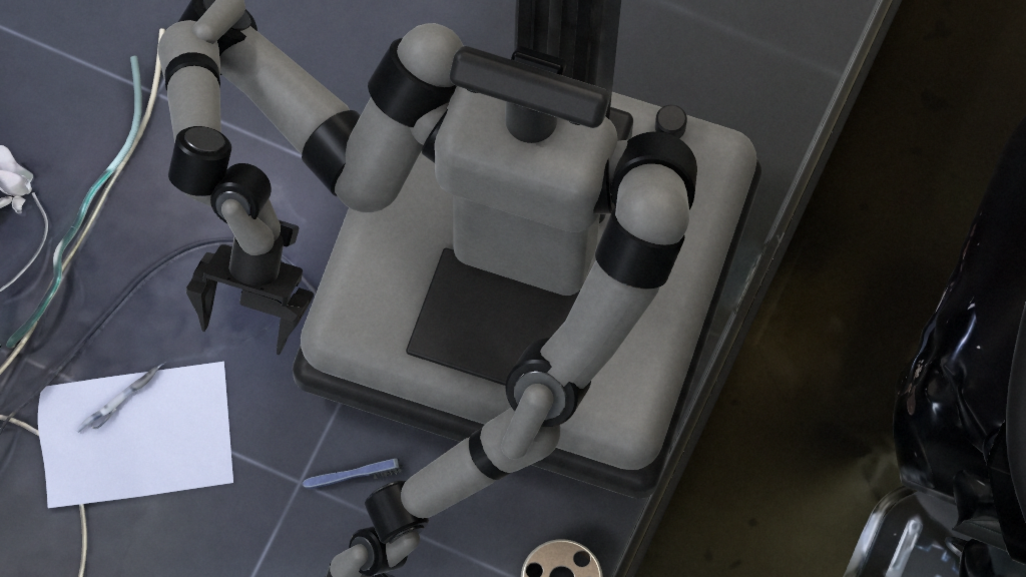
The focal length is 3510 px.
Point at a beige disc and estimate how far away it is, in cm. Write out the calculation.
Position in the image: (547, 556)
Edges: (527, 557), (596, 557)
Apparent size = 596 - 527 = 69 px
Actual size: about 8.8 cm
Distance from the camera = focal length * actual size / apparent size = 3510 * 8.8 / 69 = 447.7 cm
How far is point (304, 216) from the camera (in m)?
4.645
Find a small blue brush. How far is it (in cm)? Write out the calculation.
Position in the image: (329, 477)
Edges: (303, 485), (401, 465)
Apparent size = sqrt((401 - 303)^2 + (485 - 465)^2) = 100 px
Actual size: about 12.9 cm
Distance from the camera = focal length * actual size / apparent size = 3510 * 12.9 / 100 = 452.8 cm
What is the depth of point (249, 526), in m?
4.490
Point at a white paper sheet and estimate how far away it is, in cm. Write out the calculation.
Position in the image: (177, 417)
Edges: (41, 447), (228, 422)
Apparent size = sqrt((228 - 41)^2 + (447 - 422)^2) = 189 px
Actual size: about 24.2 cm
Distance from the camera = focal length * actual size / apparent size = 3510 * 24.2 / 189 = 449.4 cm
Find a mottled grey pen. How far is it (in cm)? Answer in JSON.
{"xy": [140, 381], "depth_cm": 454.3}
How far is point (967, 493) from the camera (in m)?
4.233
